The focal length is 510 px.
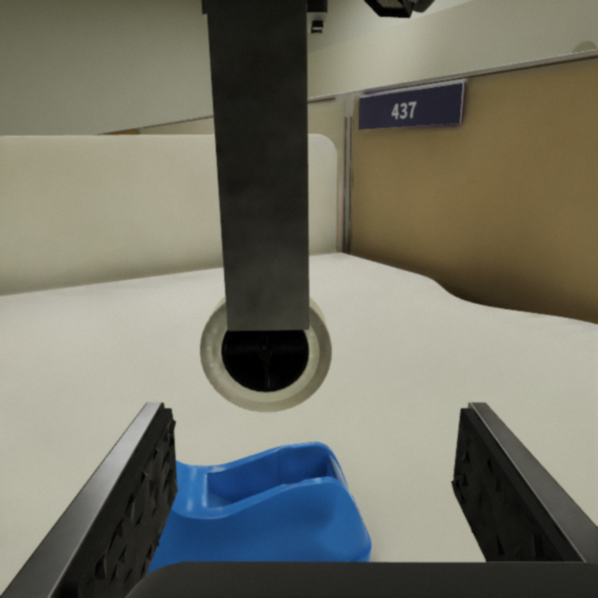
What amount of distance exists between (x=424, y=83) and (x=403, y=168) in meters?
0.121

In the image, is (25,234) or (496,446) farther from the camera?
(25,234)

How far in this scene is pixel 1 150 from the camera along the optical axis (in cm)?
62.7

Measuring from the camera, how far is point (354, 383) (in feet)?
1.324

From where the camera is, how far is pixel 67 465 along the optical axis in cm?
30.2

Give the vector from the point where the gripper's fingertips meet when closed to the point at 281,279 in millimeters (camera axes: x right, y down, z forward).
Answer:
(-9, -40, 23)

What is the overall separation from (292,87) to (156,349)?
0.389 m

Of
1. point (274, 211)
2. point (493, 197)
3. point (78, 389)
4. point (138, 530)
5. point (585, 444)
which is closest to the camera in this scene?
point (138, 530)

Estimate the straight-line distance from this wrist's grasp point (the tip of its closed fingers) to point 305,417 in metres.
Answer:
0.239

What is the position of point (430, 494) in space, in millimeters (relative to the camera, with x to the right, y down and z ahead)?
(70, 104, 273)

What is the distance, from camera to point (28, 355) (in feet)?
1.536

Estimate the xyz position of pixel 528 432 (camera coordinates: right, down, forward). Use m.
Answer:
(0.149, 0.086, 0.332)

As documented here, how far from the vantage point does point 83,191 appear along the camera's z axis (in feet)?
2.245

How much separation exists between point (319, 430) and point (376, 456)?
45 millimetres

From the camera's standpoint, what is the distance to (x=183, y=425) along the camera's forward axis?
13.58 inches

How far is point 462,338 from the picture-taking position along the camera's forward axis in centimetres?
49.6

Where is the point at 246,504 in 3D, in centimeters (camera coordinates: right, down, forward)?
(-2.2, 8.6, 21.3)

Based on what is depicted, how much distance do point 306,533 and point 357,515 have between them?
0.023m

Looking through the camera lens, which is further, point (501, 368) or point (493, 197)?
point (493, 197)

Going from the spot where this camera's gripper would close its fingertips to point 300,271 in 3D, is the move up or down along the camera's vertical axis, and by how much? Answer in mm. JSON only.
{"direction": "up", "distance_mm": 43}

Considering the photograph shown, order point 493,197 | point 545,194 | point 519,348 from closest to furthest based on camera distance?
point 519,348 < point 545,194 < point 493,197

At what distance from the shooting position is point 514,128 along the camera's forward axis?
0.604m

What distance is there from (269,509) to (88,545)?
14.9 centimetres

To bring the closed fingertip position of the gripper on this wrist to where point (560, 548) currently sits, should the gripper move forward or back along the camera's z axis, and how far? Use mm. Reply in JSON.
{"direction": "back", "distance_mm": 46}

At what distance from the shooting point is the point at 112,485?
8.6cm

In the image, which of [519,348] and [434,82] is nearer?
[519,348]
